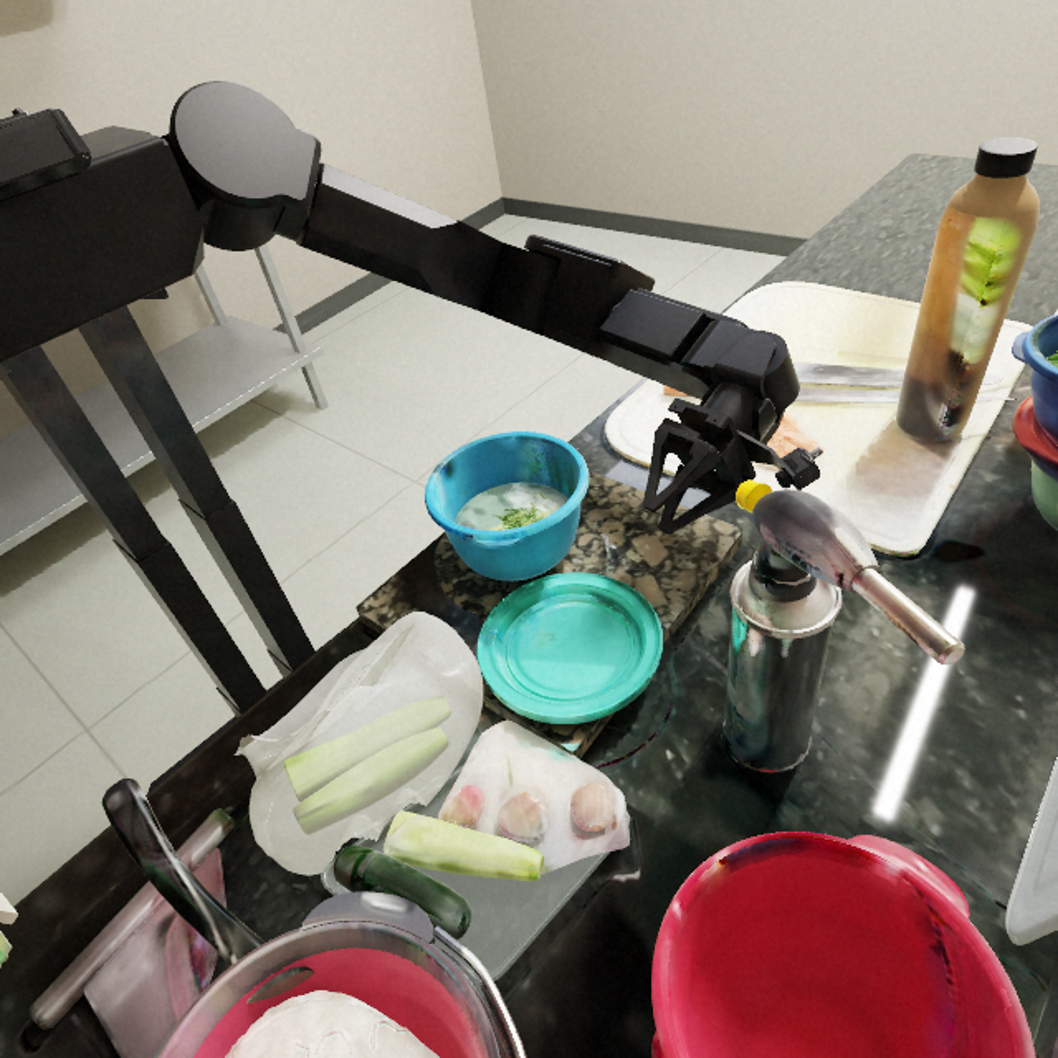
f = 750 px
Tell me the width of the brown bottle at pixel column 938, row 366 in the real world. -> 8.5 cm
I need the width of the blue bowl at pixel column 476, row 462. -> 15.5 cm
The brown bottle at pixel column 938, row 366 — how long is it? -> 28.4 cm
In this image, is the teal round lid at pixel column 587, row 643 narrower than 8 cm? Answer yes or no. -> No
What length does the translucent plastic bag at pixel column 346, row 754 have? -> 22.5 cm
